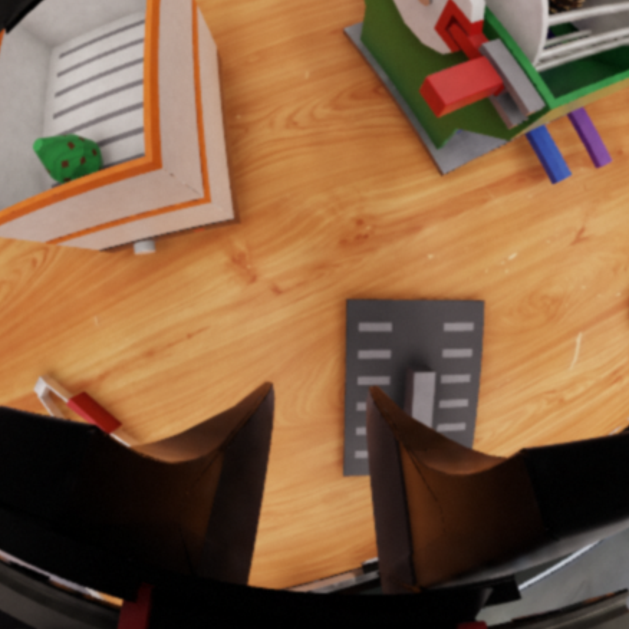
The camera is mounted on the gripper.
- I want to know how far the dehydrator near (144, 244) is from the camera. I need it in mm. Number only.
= 247
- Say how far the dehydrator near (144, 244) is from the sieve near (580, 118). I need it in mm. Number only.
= 339
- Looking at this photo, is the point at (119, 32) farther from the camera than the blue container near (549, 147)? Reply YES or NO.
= NO
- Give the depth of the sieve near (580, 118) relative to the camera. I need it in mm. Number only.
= 210
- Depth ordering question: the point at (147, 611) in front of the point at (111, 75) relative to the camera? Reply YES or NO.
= YES
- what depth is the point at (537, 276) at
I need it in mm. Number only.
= 272
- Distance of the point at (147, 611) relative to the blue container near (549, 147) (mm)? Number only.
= 314
